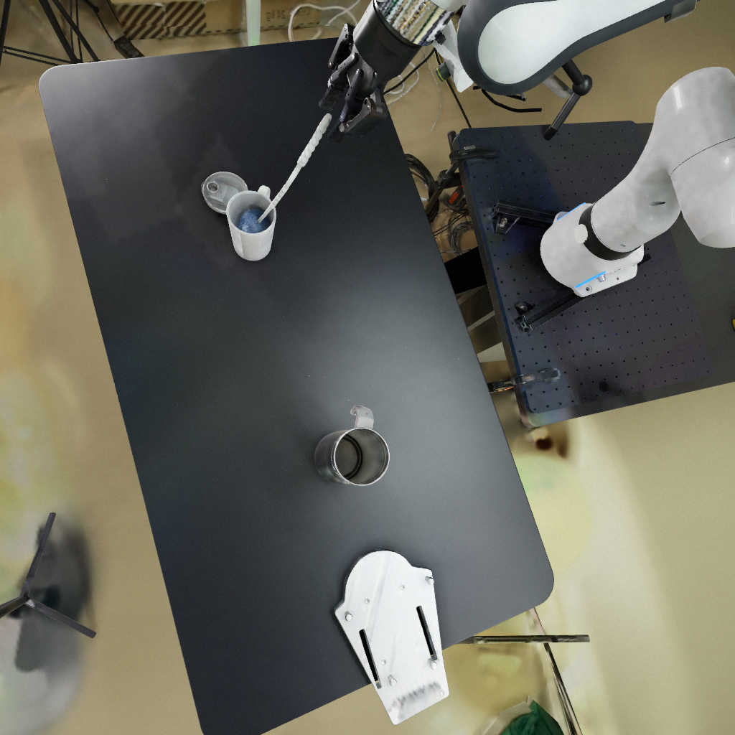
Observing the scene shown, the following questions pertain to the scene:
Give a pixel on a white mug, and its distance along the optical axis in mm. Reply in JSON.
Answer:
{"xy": [255, 244], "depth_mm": 870}

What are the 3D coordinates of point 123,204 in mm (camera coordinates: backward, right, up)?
(-919, -469, 314)

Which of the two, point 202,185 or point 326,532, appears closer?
point 326,532

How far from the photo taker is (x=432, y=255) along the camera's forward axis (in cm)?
103.3

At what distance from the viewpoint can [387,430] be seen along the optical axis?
940 millimetres

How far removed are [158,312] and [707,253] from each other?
1.246 metres

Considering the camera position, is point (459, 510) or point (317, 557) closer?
point (317, 557)

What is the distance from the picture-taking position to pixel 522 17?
419 millimetres

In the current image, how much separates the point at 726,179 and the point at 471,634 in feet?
2.763

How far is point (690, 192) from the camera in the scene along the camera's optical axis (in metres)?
0.669

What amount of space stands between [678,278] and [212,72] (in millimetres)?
1128

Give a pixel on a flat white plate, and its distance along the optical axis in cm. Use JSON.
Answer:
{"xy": [386, 586], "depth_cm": 86.3}

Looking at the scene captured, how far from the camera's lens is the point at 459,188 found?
115.8cm

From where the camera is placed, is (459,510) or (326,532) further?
(459,510)

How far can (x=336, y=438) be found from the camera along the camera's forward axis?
0.737 metres

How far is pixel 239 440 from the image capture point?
34.64 inches

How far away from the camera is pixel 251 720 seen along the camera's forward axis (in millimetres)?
799

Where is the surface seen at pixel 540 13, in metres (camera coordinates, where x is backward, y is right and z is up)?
(-0.416, 0.150, 0.307)

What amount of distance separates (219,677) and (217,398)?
47.2 centimetres

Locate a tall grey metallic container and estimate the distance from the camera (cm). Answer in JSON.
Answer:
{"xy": [365, 446], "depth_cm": 85.5}
